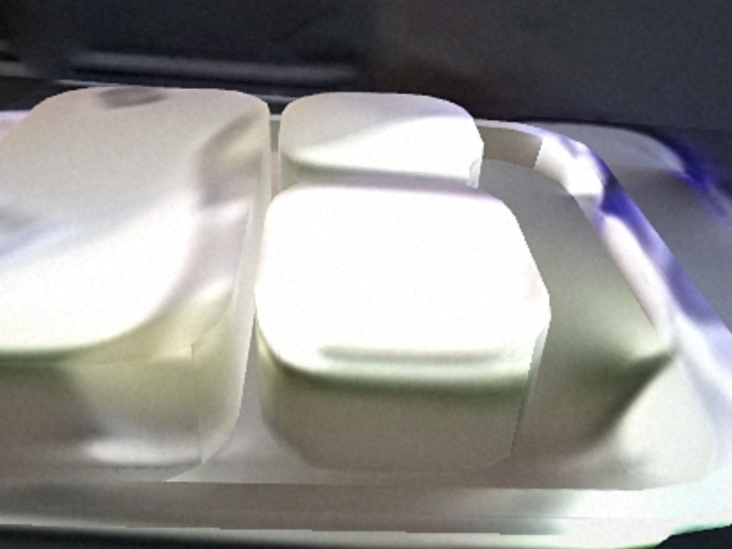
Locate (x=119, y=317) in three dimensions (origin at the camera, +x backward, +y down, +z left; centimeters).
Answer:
(-13.5, 0.8, 4.7)

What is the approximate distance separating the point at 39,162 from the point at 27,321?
0.073 metres

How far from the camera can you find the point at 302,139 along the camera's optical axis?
0.210 meters

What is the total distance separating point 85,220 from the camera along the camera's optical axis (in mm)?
165

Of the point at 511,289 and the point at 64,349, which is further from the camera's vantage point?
the point at 511,289

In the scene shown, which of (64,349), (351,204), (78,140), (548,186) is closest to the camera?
(64,349)

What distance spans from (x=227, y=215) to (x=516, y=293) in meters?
0.069

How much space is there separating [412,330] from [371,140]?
0.293 feet

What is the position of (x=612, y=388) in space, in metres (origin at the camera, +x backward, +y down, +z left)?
(-0.175, 0.027, -0.058)

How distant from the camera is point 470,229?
0.170m

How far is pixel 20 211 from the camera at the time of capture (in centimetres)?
16.7

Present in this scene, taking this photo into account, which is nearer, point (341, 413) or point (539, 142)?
point (341, 413)

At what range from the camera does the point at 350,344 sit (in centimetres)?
13.2

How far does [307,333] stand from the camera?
0.134 metres

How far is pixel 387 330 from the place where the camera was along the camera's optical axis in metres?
0.137

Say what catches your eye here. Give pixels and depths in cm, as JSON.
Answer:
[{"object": "white rounded block", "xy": [376, 316], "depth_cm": 14.0}]

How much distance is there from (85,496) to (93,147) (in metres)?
0.108

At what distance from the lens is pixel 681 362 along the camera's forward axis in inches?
7.16
